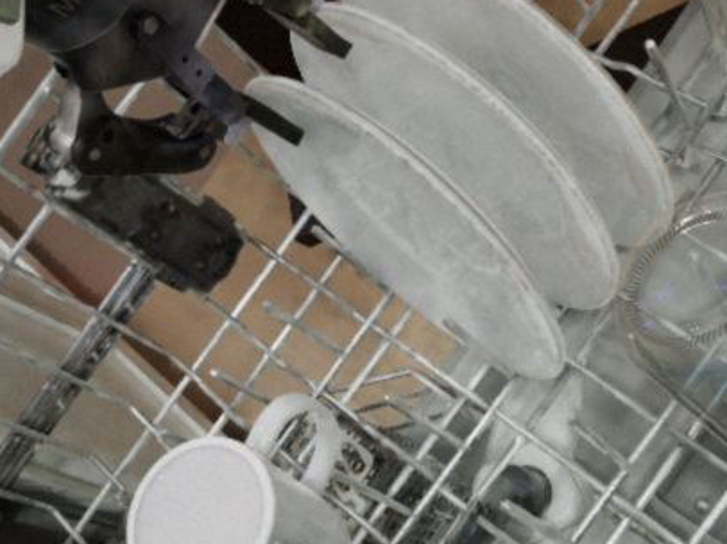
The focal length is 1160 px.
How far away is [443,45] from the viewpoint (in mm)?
586

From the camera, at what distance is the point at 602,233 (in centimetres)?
49.3

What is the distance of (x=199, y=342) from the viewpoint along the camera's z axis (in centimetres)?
148.2

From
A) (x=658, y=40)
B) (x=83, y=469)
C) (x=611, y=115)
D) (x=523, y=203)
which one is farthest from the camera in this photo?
(x=658, y=40)

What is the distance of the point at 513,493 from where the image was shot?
0.575 metres

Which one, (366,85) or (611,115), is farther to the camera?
(366,85)

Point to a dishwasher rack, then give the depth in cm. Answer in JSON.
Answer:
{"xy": [521, 480], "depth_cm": 57.6}

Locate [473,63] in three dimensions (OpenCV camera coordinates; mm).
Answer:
(54, -102, 576)

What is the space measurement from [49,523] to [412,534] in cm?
32.9

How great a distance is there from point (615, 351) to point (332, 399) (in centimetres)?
43.5

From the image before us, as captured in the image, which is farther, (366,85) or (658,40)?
(658,40)

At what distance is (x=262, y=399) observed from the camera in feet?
2.054

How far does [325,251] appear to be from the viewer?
143.8cm

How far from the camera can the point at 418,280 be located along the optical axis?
25.03 inches

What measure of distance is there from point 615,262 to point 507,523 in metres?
0.152

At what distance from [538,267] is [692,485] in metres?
0.406

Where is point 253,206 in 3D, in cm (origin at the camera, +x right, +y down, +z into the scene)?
(-14.5, -8.6, 151.9)

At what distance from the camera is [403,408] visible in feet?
1.794
